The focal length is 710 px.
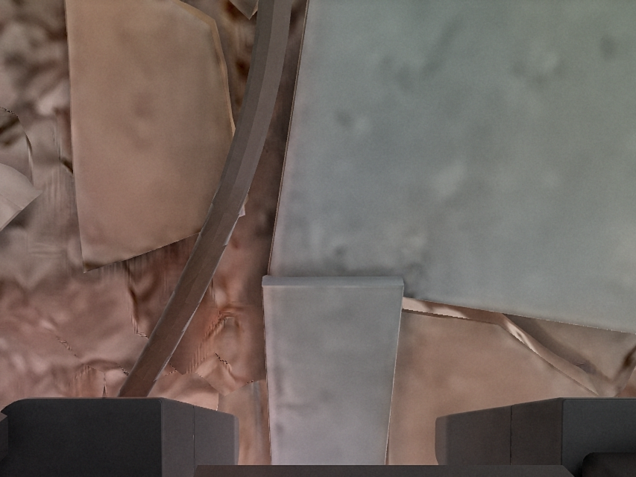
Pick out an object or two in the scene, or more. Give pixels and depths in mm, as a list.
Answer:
- narrow grey offcut (336, 341): 177 mm

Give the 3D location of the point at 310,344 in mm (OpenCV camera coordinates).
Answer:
(-2, 27, 178)

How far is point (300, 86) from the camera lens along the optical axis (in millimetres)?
155

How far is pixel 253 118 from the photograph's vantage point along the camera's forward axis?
148 millimetres

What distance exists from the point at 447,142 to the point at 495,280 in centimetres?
3.8

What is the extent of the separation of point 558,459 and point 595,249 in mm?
66

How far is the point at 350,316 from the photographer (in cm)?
17.4

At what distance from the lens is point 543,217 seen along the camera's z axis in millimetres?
168

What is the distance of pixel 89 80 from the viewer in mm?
160

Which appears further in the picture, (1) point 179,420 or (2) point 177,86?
(2) point 177,86

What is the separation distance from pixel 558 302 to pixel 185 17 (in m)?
0.11

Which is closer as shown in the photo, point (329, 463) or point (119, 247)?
point (119, 247)

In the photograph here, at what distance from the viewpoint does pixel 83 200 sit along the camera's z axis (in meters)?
0.17

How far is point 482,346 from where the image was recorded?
0.20 metres

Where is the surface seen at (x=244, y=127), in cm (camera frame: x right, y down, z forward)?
(-1.6, -2.3, 14.9)

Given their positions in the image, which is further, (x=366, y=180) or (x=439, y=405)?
(x=439, y=405)

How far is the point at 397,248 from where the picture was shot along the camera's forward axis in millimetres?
171

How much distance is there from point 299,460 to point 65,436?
0.09 metres
